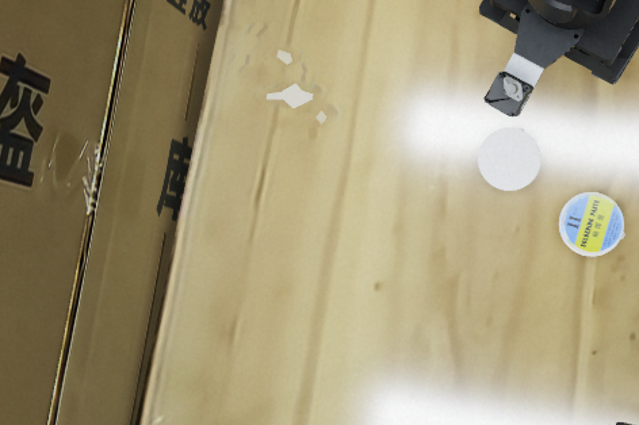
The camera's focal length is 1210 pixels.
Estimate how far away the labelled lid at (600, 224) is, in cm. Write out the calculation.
Physical span ~ 5.4 cm
Endpoints: (559, 224), (624, 224)
Span in pixels = 624 - 559 = 65 px
Distance = focal length * physical span / span in pixels = 1210 * 5.4 / 65 = 100.5 cm
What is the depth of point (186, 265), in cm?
110.3
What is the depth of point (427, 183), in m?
1.069
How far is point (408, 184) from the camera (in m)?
1.072
